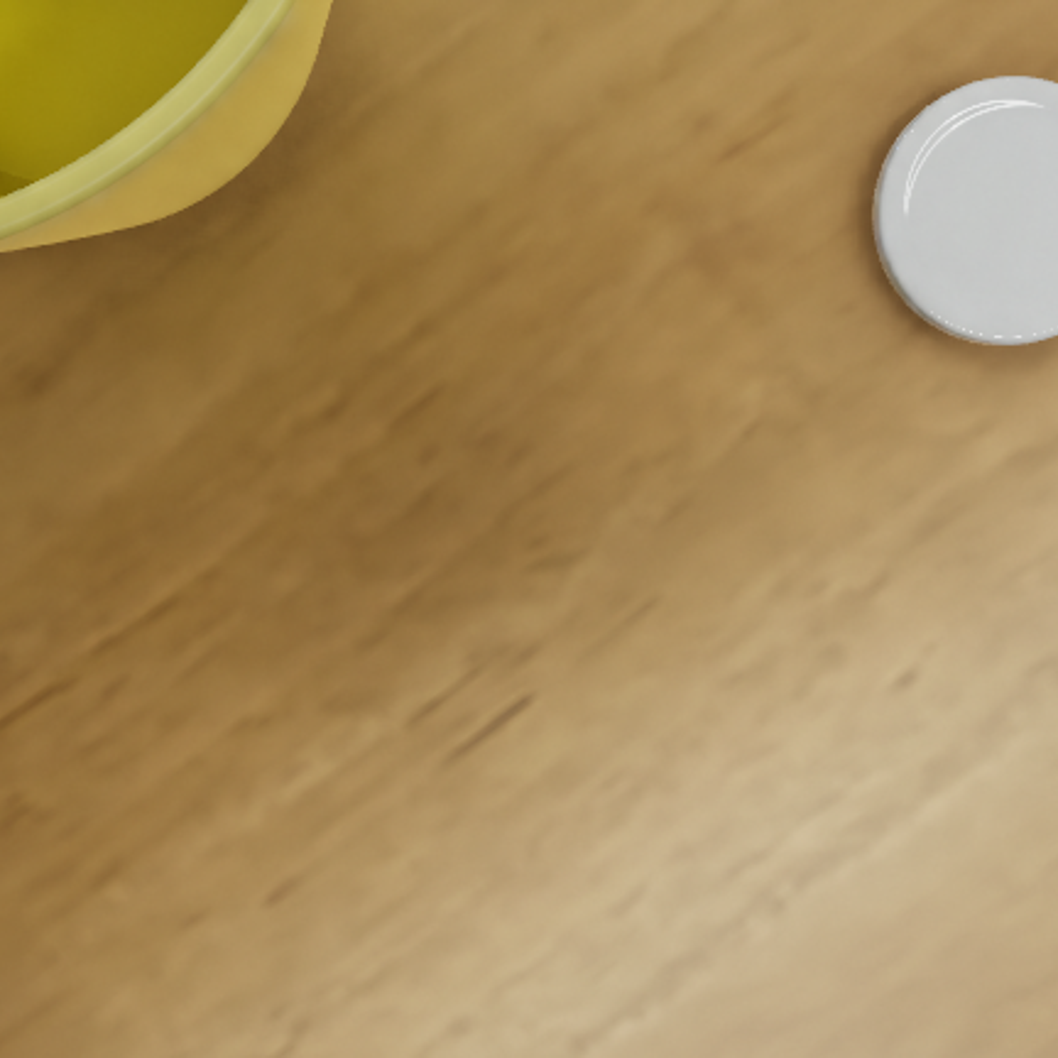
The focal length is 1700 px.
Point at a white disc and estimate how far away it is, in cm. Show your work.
Position in the image: (1037, 189)
Edges: (1007, 76), (1007, 345)
Size in pixels = 345 - 76 = 269 px
Real size: about 2.9 cm
Depth = focal length * real size / size in pixels = 1700 * 2.9 / 269 = 18.3 cm
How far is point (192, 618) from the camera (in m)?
0.195
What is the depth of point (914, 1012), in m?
0.198
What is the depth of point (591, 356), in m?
0.193
